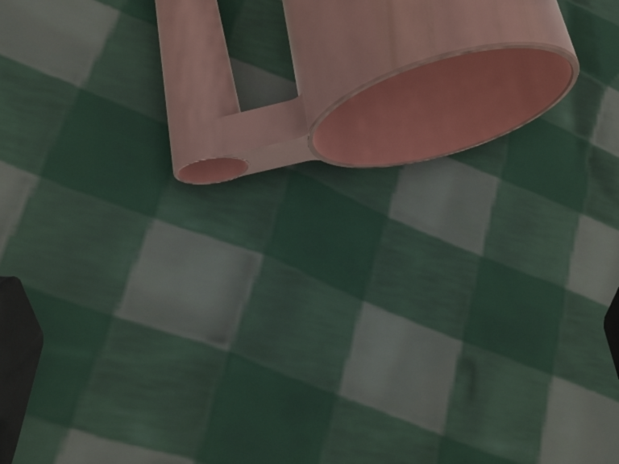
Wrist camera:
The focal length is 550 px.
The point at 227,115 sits 15.9 cm from the camera.
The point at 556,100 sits 16.0 cm from the camera.
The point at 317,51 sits 14.0 cm from the camera.
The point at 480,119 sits 18.6 cm from the camera.
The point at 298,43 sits 15.0 cm from the camera.
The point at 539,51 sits 16.3 cm from the camera.
